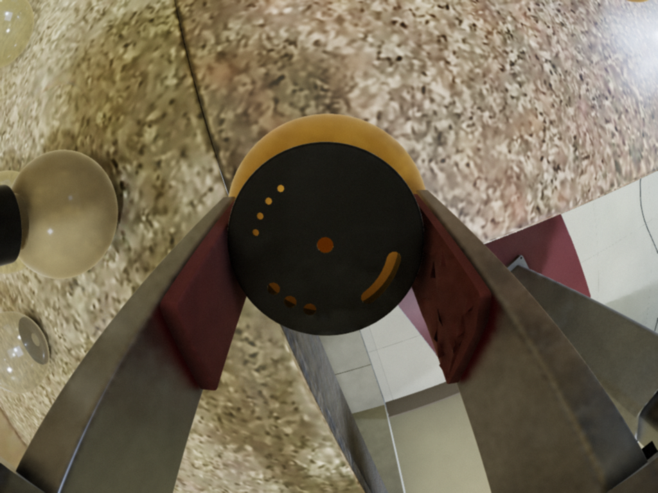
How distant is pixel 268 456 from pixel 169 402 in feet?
0.77

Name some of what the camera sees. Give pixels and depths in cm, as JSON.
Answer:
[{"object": "beige spice jar", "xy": [64, 189], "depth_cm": 11.1}]

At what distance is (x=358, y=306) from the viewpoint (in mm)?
62

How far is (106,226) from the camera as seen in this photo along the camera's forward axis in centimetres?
14.1

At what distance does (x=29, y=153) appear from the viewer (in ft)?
0.53

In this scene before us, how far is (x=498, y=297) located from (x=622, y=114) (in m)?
0.28

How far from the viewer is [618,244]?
3.416 ft

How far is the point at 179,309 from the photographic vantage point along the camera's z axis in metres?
0.04

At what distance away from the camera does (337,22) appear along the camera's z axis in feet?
0.48

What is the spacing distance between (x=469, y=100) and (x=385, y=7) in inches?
3.16

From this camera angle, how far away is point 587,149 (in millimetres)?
157

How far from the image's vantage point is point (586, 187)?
163mm

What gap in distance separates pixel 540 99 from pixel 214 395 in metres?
0.32

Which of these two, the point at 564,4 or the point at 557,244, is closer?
the point at 564,4

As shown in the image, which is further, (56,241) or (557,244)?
(557,244)

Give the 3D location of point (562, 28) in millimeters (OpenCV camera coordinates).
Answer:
(185, -173, 138)

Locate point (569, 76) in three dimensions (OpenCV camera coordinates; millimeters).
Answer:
(181, -128, 147)

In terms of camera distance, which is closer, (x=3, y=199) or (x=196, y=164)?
(x=3, y=199)
